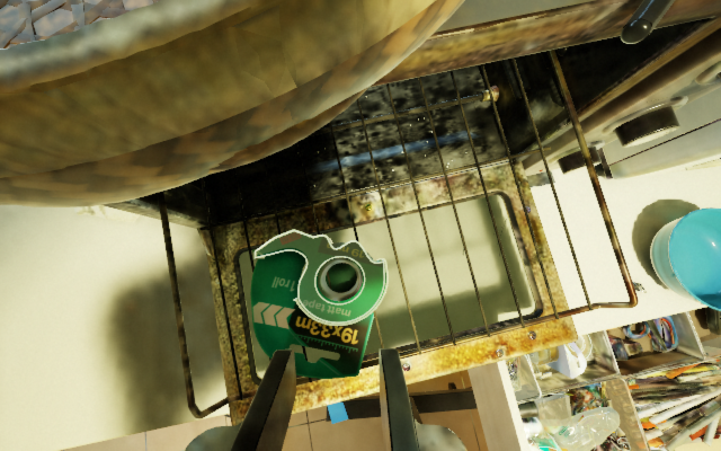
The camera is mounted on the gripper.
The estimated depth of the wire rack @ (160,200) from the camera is 183 mm.
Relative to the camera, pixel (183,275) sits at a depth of 331 mm.
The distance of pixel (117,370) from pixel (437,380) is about 1189 mm.
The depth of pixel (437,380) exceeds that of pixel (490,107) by 872 mm.
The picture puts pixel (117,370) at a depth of 312 mm.
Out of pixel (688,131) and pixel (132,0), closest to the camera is pixel (132,0).
